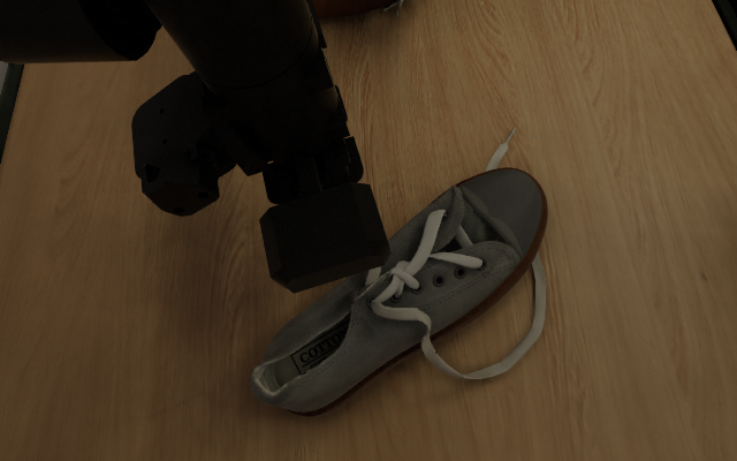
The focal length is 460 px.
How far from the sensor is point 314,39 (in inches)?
7.96

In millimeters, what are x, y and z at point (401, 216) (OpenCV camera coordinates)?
(28, -12, 391)

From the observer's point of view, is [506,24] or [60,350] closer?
[60,350]

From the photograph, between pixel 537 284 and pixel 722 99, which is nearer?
pixel 537 284

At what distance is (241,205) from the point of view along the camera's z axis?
0.413m

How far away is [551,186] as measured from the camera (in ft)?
1.264

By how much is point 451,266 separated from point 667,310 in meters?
0.169

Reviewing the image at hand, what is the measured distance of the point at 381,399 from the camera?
340 mm

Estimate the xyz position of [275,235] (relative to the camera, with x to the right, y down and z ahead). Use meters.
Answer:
(-0.046, 0.003, 0.227)

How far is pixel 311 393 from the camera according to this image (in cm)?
29.3

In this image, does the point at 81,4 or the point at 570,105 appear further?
the point at 570,105

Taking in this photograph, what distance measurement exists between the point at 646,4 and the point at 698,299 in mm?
289

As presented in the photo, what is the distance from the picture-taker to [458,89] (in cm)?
43.1

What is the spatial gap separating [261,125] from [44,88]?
0.421 m

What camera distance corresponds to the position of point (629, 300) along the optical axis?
1.132 feet

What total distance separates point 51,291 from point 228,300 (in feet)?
0.543

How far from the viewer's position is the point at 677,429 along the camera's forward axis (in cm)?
31.1

